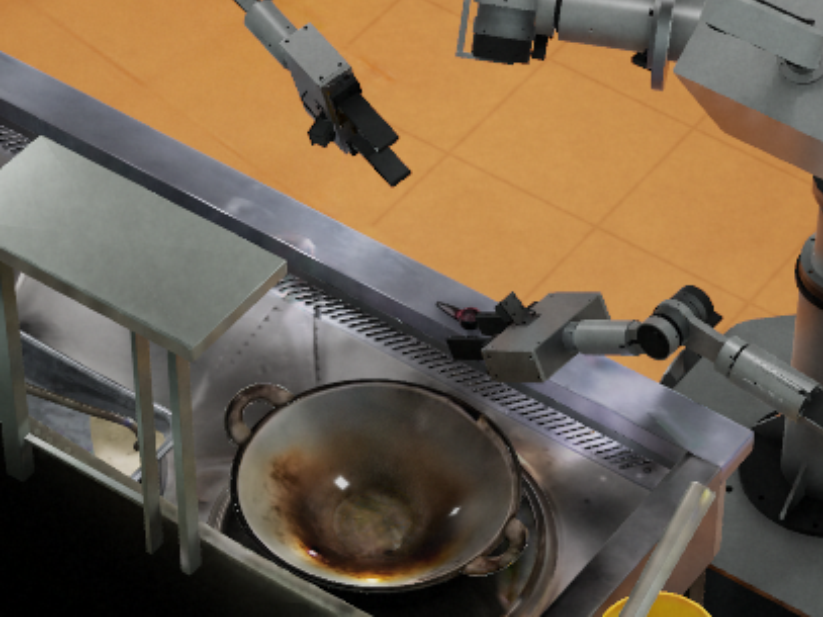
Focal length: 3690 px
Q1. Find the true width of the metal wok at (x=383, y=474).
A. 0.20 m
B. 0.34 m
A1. B

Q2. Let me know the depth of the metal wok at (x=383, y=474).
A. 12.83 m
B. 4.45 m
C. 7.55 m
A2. B

